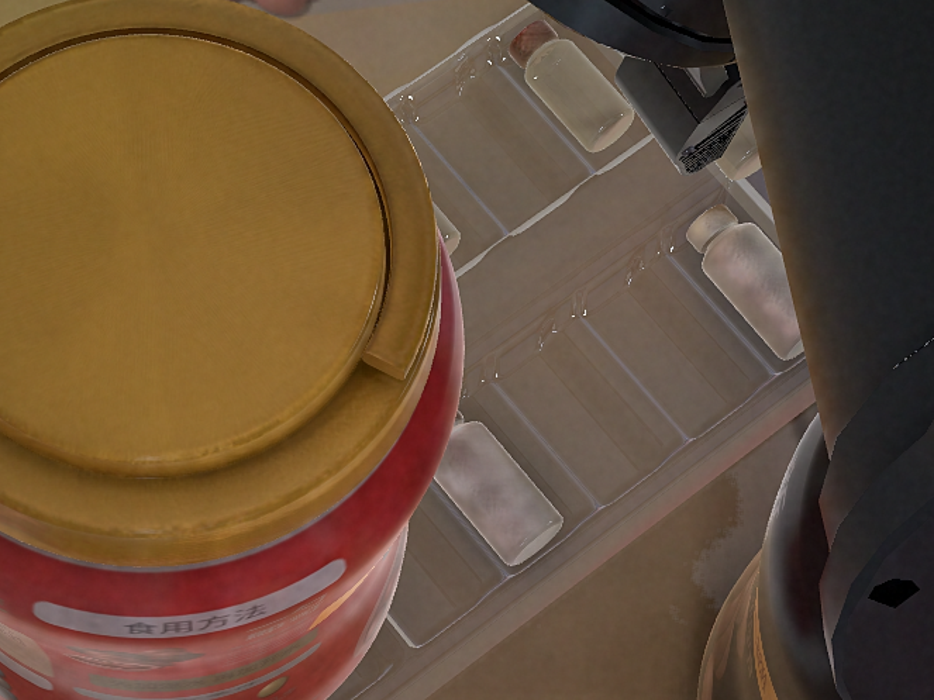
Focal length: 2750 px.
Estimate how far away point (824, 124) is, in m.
0.351
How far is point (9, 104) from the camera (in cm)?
58.4
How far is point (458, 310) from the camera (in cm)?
61.9
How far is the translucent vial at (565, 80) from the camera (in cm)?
84.0
